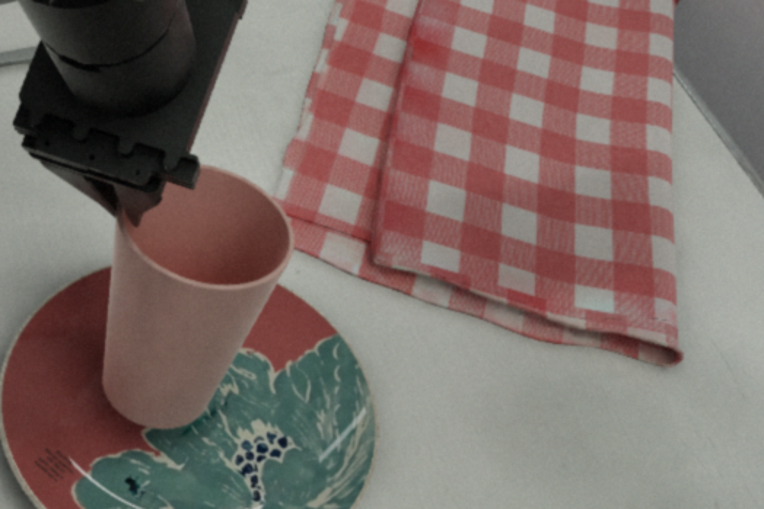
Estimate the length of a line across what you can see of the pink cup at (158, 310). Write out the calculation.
Real size ≈ 13.9 cm
Edge pixels: (108, 399), (236, 174)
Size in pixels = √((236 - 108)² + (399 - 174)²) = 259 px
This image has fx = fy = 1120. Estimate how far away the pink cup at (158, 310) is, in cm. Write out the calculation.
Depth = focal length · real size / size in pixels = 1120 · 13.9 / 259 = 60.1 cm
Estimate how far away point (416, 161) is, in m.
0.83
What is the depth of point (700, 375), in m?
0.78
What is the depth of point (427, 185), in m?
0.82
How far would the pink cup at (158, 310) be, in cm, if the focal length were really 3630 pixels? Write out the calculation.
Depth = focal length · real size / size in pixels = 3630 · 13.9 / 259 = 194.8 cm
